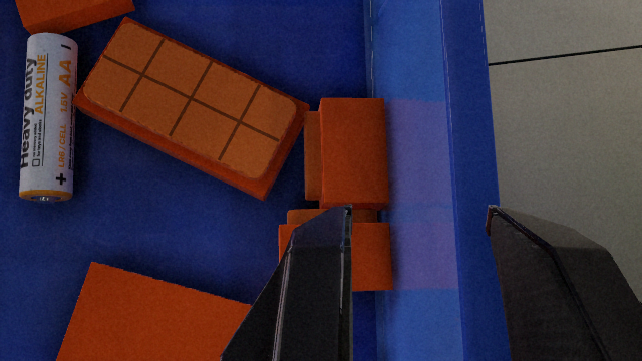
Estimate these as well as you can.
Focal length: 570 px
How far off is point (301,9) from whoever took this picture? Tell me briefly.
The camera is separated from point (301,9) by 0.193 m.

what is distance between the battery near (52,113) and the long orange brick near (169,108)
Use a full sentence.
The Euclidean distance from the battery near (52,113) to the long orange brick near (169,108) measures 0.033 m.

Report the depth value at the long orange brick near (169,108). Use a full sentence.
In this image, the depth of the long orange brick near (169,108) is roughly 0.168 m.

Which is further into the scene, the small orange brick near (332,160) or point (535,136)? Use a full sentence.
Between point (535,136) and the small orange brick near (332,160), the one that lies farther from the camera is point (535,136).

